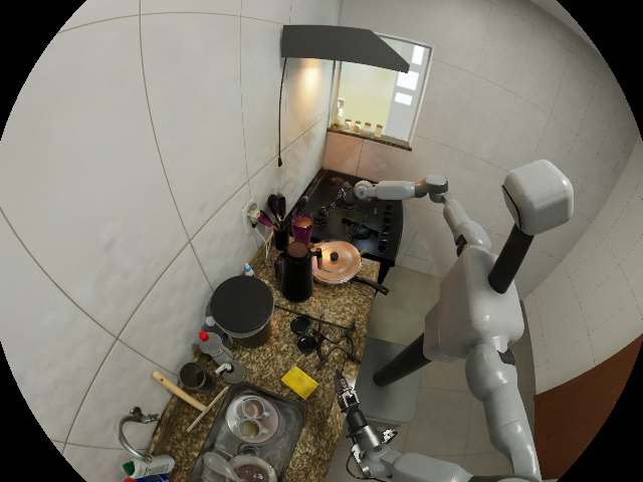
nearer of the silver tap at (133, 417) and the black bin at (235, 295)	the silver tap
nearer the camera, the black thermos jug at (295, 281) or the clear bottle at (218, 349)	the clear bottle
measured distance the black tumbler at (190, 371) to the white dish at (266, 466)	0.486 metres
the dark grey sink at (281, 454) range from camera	0.633 metres
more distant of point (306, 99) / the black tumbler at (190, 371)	point (306, 99)
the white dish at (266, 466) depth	0.572 metres
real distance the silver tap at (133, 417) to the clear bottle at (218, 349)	0.368 metres
